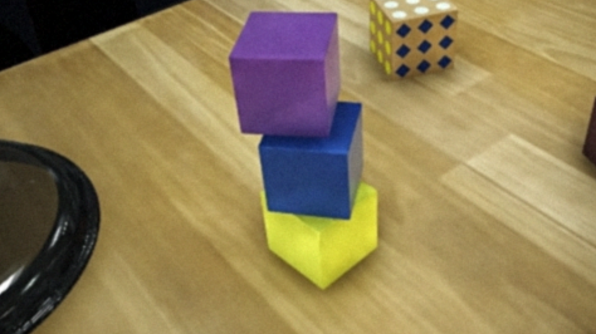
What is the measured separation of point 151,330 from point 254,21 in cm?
9.7

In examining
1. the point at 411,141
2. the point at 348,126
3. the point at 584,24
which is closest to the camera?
the point at 348,126

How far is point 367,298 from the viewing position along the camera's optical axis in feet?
0.693

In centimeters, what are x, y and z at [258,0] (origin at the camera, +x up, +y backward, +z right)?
(9.1, -37.3, -2.2)

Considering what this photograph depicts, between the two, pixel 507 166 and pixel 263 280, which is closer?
pixel 263 280

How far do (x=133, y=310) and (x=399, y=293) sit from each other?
83 mm

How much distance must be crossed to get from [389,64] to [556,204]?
0.322 ft

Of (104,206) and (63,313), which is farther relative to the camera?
(104,206)

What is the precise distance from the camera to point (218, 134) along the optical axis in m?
0.282

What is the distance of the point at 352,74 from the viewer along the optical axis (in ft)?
1.014

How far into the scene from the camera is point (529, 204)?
0.778ft

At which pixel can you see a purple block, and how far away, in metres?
(298, 53), 0.177 metres

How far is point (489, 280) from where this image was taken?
0.213m

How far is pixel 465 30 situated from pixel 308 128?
17.2 centimetres

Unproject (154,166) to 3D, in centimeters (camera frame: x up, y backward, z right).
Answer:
(0.0, -27.0, -5.6)

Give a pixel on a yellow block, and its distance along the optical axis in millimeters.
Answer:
[297, 235], 209 millimeters

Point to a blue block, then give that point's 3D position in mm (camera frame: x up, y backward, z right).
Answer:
[323,185], at (-5, -194, 7)

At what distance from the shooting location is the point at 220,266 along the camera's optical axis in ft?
0.742

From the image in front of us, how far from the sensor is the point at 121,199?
0.256m

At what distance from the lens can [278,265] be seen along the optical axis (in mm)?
225

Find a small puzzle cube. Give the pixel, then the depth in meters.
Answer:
(423, 15), 0.285 meters
